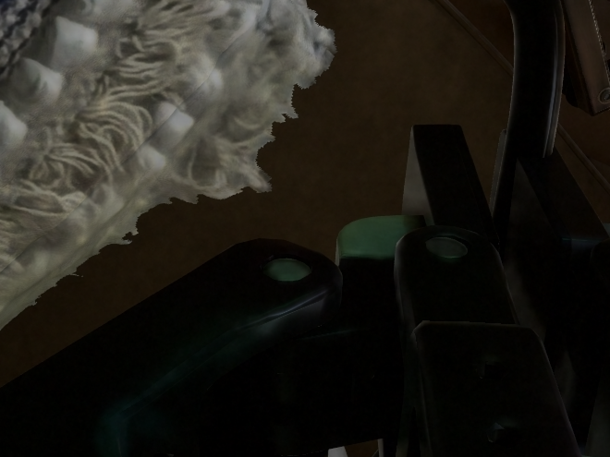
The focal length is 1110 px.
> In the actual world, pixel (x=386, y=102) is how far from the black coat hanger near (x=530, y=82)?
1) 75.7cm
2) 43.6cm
2
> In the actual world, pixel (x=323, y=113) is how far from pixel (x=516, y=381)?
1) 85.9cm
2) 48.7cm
2
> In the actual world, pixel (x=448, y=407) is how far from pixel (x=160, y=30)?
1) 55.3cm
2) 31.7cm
2
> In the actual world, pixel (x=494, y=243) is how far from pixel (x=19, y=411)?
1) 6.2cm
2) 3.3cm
1
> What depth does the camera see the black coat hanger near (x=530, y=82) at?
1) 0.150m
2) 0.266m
1
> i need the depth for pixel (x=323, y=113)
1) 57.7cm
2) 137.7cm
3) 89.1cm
1
